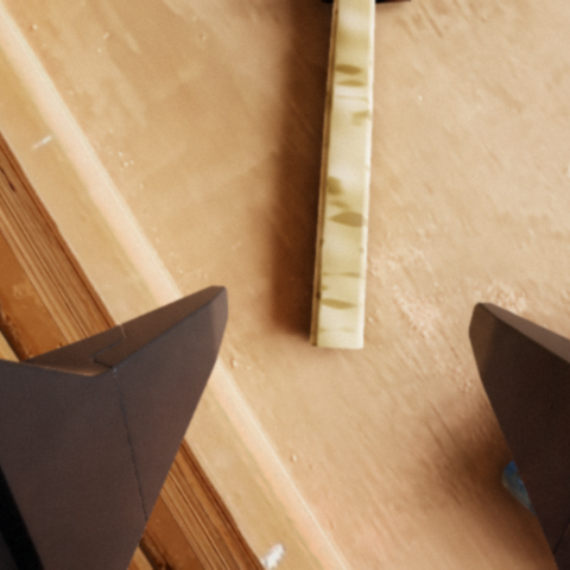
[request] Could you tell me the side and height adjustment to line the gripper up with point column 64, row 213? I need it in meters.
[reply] Shift it 0.144 metres left and 0.000 metres up.
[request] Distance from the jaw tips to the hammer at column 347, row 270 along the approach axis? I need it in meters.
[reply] 0.072 metres more.
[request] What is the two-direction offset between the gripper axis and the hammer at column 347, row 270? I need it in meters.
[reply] It's 0.003 metres right and 0.018 metres down in the gripper's frame.
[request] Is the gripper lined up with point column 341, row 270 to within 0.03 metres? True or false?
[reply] true
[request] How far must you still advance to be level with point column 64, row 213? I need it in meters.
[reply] Roughly 0.097 metres.
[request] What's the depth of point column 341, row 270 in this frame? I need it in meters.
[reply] Maybe 0.185 metres.
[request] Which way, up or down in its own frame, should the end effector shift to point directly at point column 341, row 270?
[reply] In the gripper's own frame, pointing straight at point column 341, row 270 requires the gripper to move down.
